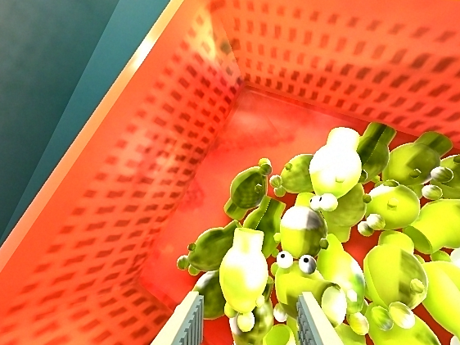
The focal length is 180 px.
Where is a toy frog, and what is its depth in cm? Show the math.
Location: (386, 271)
Edges: (387, 230), (404, 328)
Apparent size = sqrt((404 - 387)**2 + (328 - 230)**2) = 99 px
Real size ~ 5.7 cm
Distance from the camera = focal length * real size / apparent size = 180 * 5.7 / 99 = 10.4 cm
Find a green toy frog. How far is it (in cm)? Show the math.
Location: (234, 270)
Edges: (219, 279), (266, 279)
Apparent size = 266 - 219 = 47 px
Real size ~ 3.0 cm
Distance from the camera = focal length * real size / apparent size = 180 * 3.0 / 47 = 11.5 cm
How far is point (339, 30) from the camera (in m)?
0.120
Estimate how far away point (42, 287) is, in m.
0.112
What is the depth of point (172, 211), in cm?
17.8
